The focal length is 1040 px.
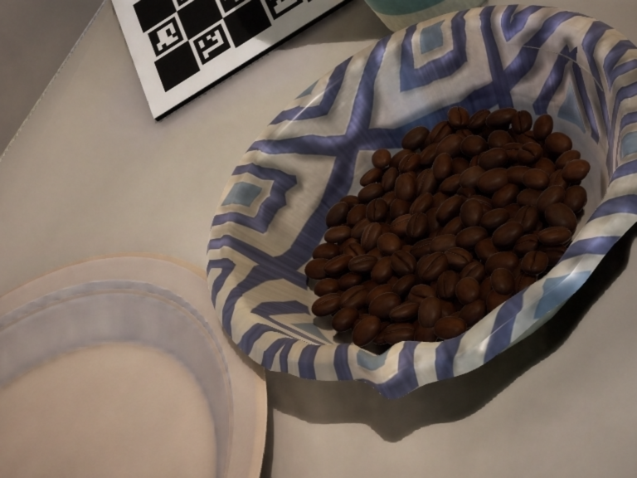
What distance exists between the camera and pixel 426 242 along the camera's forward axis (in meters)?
0.32

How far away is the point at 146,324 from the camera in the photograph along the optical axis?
15.09 inches

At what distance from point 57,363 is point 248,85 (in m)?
0.15

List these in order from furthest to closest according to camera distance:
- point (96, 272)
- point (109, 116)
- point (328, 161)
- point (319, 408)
point (109, 116) > point (96, 272) > point (328, 161) > point (319, 408)

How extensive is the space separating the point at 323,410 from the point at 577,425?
0.08m

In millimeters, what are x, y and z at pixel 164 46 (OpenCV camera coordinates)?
(-75, -93, 502)

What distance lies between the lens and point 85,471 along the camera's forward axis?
35.7 centimetres

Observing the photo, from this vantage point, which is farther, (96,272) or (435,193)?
(96,272)

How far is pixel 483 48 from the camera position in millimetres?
347

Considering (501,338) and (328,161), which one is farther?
(328,161)

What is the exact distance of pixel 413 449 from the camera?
29.4cm

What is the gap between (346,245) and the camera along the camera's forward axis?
344 mm

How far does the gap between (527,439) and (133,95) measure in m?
0.31

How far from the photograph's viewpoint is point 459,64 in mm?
355

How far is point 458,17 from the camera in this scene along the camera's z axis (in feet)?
1.15

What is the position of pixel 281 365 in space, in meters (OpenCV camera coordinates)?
(-0.010, 0.036, 0.292)

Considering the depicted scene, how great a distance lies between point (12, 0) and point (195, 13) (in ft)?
0.42

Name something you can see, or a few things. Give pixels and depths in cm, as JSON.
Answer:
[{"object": "coffee beans", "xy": [349, 299], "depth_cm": 32.4}]
